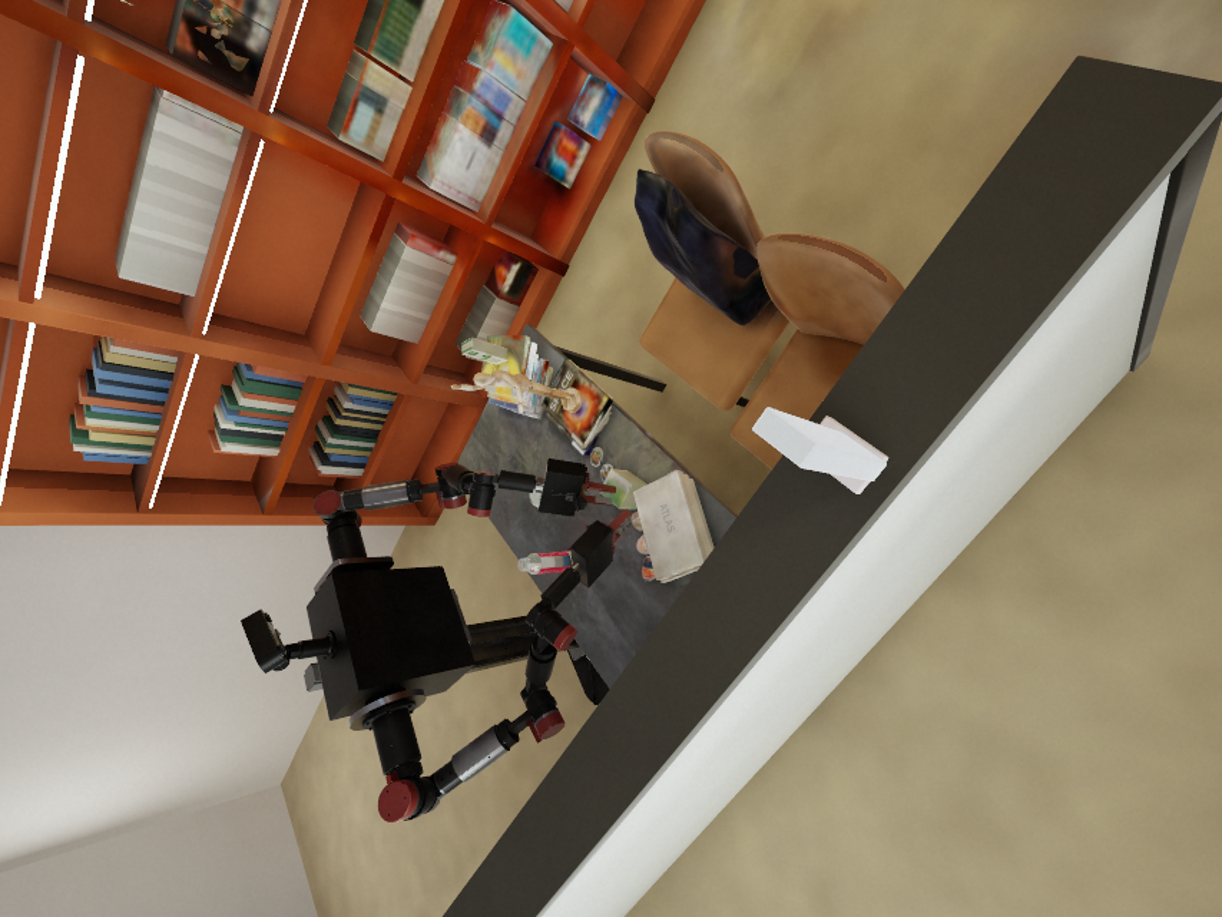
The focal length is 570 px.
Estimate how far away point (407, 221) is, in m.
2.54
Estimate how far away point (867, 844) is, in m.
1.79
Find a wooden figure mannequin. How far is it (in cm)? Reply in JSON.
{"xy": [575, 399], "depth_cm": 161.6}
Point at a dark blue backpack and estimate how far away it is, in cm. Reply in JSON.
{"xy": [691, 242], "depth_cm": 137.8}
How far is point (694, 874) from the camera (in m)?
2.16
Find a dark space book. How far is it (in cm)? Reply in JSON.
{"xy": [592, 411], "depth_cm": 159.5}
